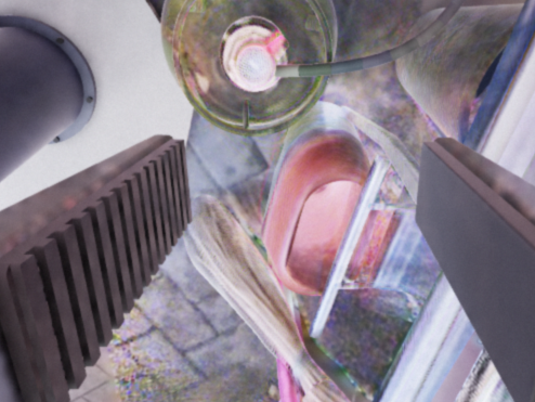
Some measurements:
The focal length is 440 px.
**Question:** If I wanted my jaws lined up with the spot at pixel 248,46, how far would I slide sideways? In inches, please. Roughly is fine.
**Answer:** left by 3in

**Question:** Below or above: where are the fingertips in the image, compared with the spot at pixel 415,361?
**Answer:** above

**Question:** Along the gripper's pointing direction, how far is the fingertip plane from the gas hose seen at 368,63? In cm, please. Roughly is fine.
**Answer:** 44cm

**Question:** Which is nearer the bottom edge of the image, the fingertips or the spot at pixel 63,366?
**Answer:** the spot at pixel 63,366

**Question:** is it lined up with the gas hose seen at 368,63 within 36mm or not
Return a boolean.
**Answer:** false

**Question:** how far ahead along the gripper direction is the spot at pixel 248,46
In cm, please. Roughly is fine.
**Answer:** 44cm

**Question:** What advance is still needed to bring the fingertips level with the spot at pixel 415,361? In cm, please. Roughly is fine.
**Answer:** 14cm

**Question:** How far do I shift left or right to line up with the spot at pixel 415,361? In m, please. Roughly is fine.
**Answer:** right by 0.07m

